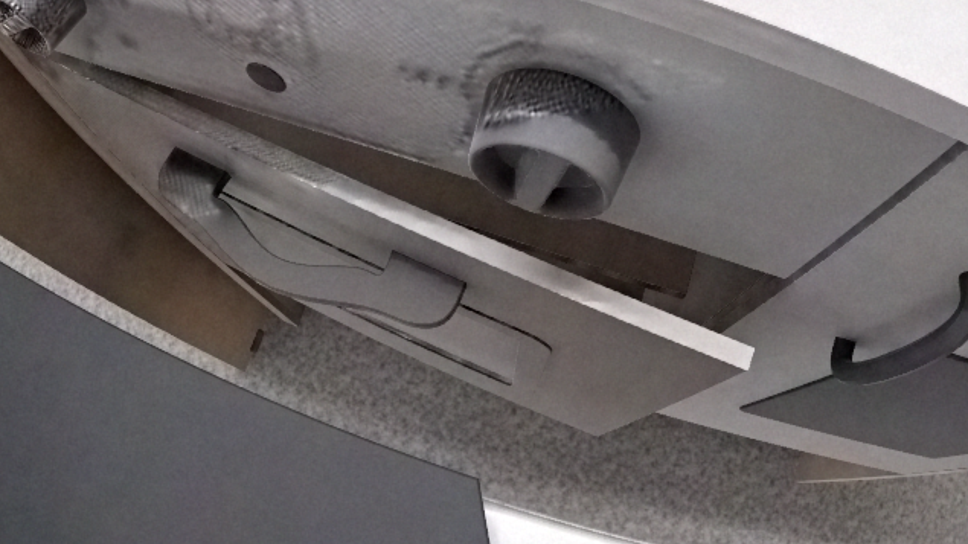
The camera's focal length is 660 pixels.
<question>need width of the grey stove knob at (525,121)</question>
<answer>My estimate is 0.036 metres.</answer>
<question>Now find how far the grey stove knob at (525,121) is from the oven door at (348,253).</question>
<answer>approx 0.158 metres</answer>
<question>I'd like the distance from the camera to the grey stove knob at (525,121).</question>
<answer>Its depth is about 0.139 metres.</answer>
